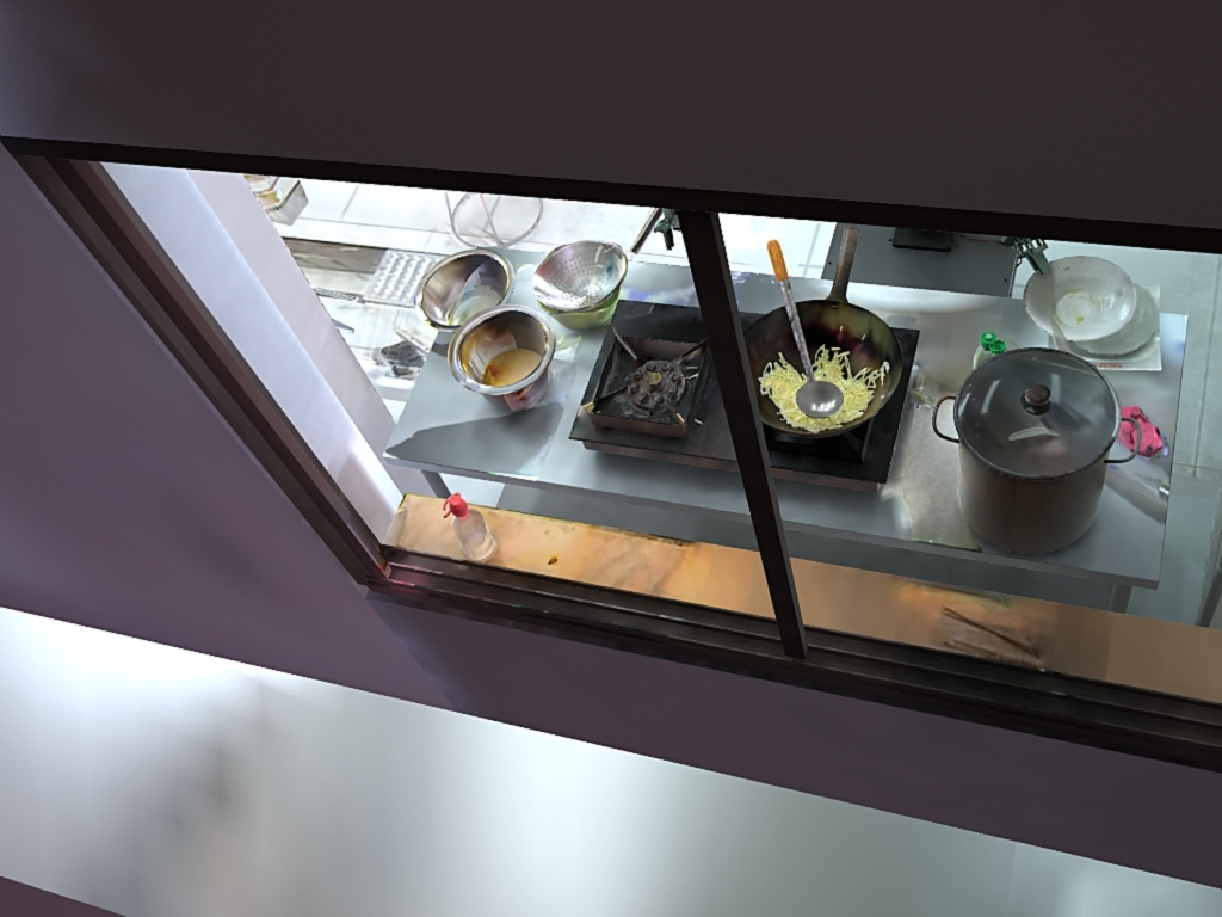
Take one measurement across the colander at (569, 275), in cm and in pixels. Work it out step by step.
Actual size ≈ 24.2 cm
Opposite edges: (534, 275), (626, 275)
Size in the image = 626 - 534 = 92 px
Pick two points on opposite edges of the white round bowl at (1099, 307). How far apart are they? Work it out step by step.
Actual size ≈ 24.3 cm
Opposite edges: (1023, 298), (1137, 298)
Size in the image = 1137 - 1023 = 114 px
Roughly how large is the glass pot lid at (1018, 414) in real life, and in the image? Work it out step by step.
Actual size ≈ 31.4 cm
Opposite edges: (953, 414), (1121, 414)
Size in the image = 1121 - 953 = 168 px
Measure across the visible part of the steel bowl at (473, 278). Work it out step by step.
Actual size ≈ 27.6 cm
Opposite edges: (416, 314), (508, 261)
Size in the image = √((508 - 416)² + (314 - 261)²) = 106 px
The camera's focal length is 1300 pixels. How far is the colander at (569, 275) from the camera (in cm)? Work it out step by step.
Depth = focal length × actual size / size in the image = 1300 × 24.2 / 92 = 342.0 cm
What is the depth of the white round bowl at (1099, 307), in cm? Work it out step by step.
Depth = focal length × actual size / size in the image = 1300 × 24.3 / 114 = 277.1 cm
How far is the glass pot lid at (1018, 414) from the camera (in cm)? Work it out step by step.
Depth = focal length × actual size / size in the image = 1300 × 31.4 / 168 = 243.0 cm
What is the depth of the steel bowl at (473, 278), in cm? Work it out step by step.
Depth = focal length × actual size / size in the image = 1300 × 27.6 / 106 = 338.5 cm
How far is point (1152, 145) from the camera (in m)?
1.282
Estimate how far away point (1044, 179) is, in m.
1.361
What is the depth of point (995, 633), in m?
2.721
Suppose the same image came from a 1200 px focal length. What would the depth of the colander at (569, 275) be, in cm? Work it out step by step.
Depth = focal length × actual size / size in the image = 1200 × 24.2 / 92 = 315.7 cm
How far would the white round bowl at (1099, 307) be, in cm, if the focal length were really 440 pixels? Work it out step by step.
Depth = focal length × actual size / size in the image = 440 × 24.3 / 114 = 93.8 cm
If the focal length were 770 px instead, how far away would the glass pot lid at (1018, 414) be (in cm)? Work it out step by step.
Depth = focal length × actual size / size in the image = 770 × 31.4 / 168 = 143.9 cm
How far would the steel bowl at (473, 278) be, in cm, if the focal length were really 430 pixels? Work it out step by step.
Depth = focal length × actual size / size in the image = 430 × 27.6 / 106 = 112.0 cm
